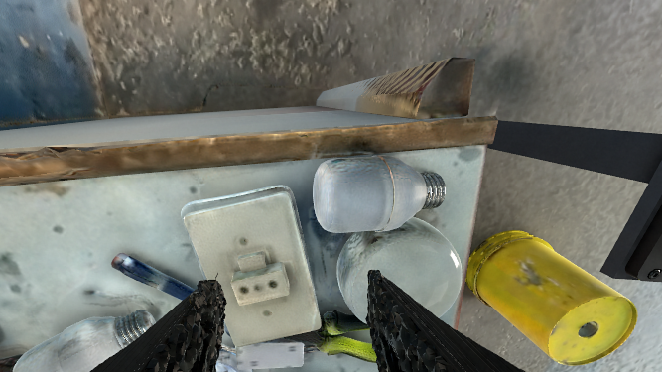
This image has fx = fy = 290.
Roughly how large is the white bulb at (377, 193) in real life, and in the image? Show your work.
True size ≈ 8.7 cm
Opposite edges: (312, 195), (445, 191)
Apparent size = √((445 − 312)² + (195 − 191)²) = 133 px
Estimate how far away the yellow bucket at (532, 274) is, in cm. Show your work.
True size ≈ 26.8 cm
Opposite edges: (523, 334), (572, 263)
Apparent size = √((572 − 523)² + (334 − 263)²) = 86 px
Depth = focal length × true size ÷ apparent size = 290 × 26.8 ÷ 86 = 90.4 cm
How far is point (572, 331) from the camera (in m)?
0.824
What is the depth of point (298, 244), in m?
0.191
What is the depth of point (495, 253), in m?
1.037
